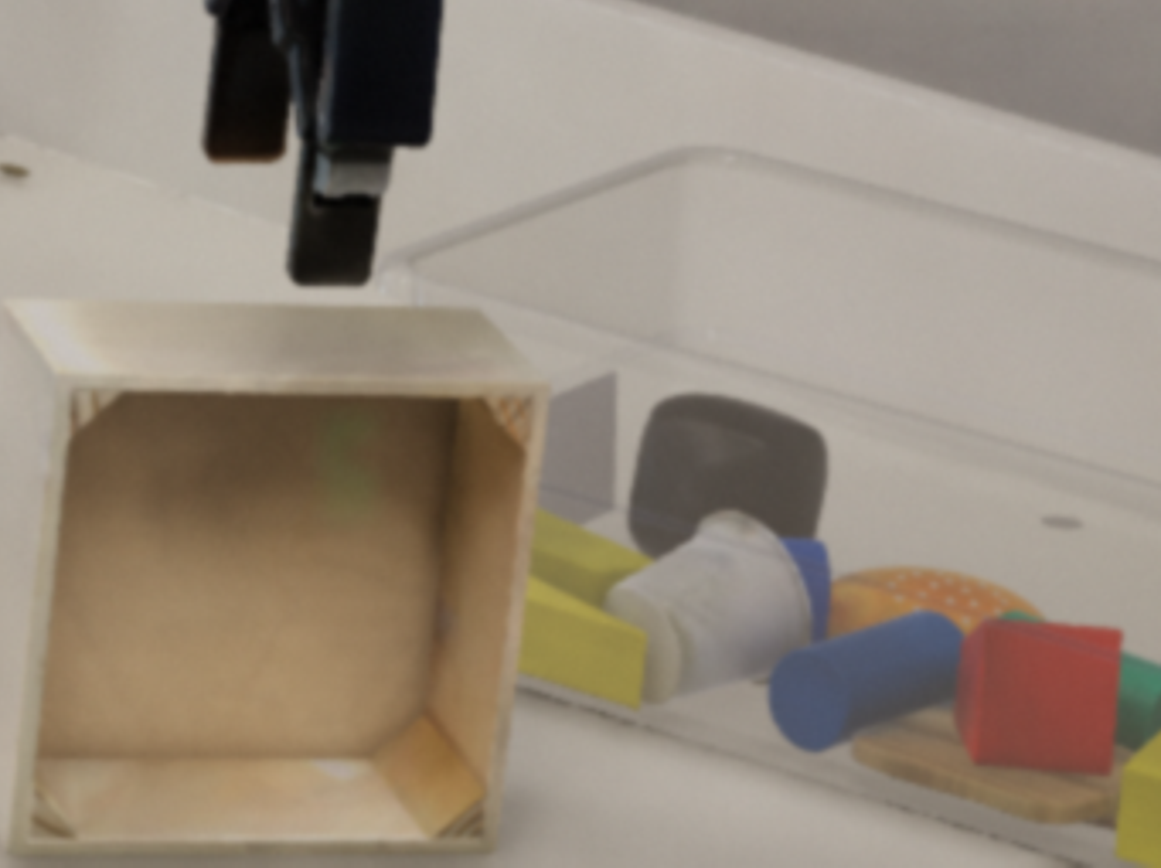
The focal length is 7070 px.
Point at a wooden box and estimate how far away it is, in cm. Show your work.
Pixel: (345, 628)
Opposite edges: (247, 854), (259, 303)
Apparent span = √((259 - 247)² + (854 - 303)²) = 551 px
Actual span ≈ 14.3 cm
Distance from the camera = focal length · actual span / apparent span = 7070 · 14.3 / 551 = 183.5 cm
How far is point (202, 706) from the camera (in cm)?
189.0
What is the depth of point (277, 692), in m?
1.895
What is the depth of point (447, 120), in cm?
235.7
